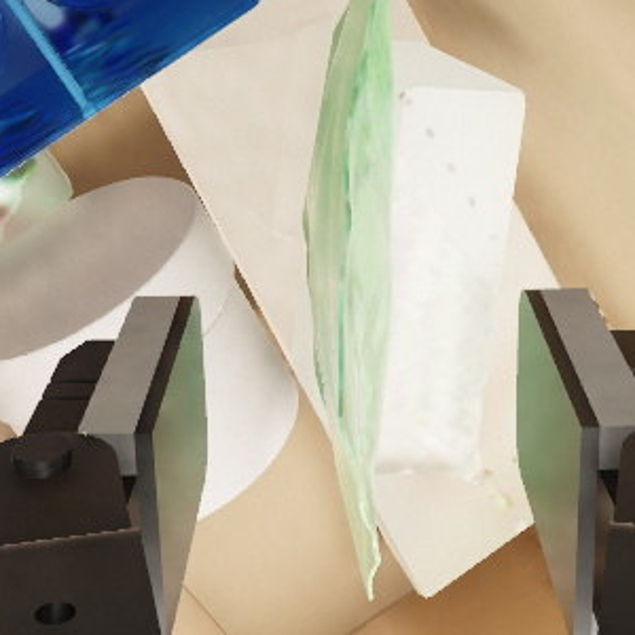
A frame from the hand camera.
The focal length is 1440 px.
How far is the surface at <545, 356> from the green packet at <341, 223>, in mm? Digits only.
46
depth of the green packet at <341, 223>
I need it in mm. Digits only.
180
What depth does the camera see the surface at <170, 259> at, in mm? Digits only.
246
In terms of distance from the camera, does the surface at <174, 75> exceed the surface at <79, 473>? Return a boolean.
true
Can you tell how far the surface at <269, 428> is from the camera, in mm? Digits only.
268
